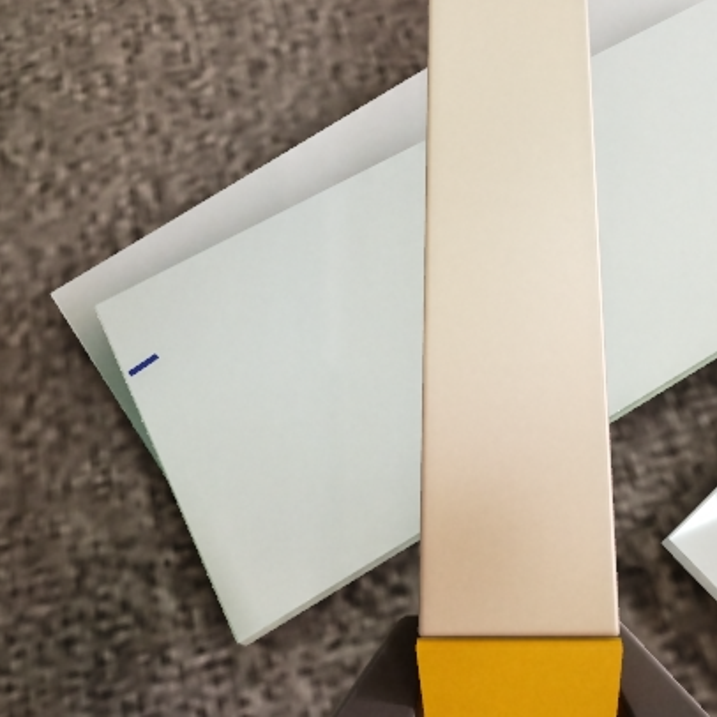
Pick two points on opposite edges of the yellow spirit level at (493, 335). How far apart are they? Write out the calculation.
Actual span ≈ 1.6 cm
Endpoints: (423, 335), (603, 335)
Span in the image = 603 − 423 = 180 px
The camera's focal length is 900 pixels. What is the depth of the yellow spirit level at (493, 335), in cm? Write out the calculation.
Distance = focal length × actual span ÷ span in the image = 900 × 1.6 ÷ 180 = 8.0 cm
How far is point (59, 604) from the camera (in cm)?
15.1
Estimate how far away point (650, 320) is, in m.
0.15
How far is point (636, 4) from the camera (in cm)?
19.1
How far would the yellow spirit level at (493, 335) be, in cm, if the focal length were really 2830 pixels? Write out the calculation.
Distance = focal length × actual span ÷ span in the image = 2830 × 1.6 ÷ 180 = 25.2 cm
